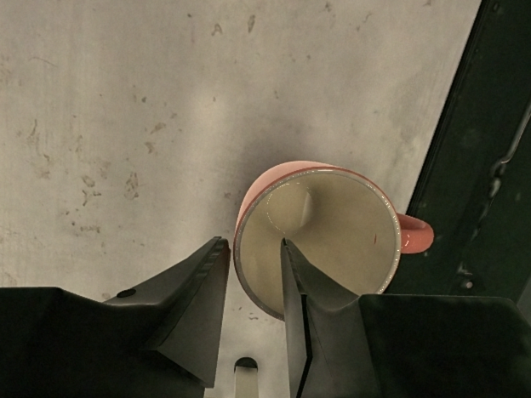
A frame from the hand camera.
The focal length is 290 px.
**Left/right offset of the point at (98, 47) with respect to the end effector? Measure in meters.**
left by 0.110 m

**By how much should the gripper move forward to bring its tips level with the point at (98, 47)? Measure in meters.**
0.133 m

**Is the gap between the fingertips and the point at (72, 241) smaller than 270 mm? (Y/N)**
Y

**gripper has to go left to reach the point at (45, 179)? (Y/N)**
Y

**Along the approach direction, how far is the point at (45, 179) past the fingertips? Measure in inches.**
2.9 in

